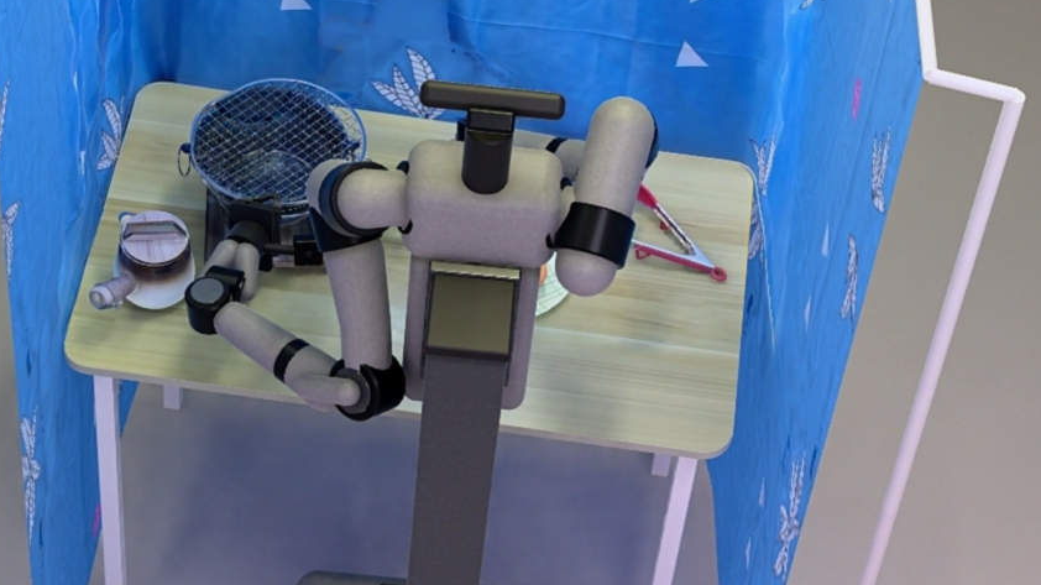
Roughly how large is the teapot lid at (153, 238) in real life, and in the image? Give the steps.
Physical size ≈ 9.6 cm
Edges: (121, 238), (187, 238)
Apparent size = 187 − 121 = 66 px
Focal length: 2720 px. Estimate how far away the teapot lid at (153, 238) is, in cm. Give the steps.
Distance = focal length × physical size / apparent size = 2720 × 9.6 / 66 = 395.6 cm
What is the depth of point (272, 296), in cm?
408.3
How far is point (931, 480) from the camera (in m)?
4.919
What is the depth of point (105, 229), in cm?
414.0
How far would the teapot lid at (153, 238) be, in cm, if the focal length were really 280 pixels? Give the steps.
Distance = focal length × physical size / apparent size = 280 × 9.6 / 66 = 40.7 cm
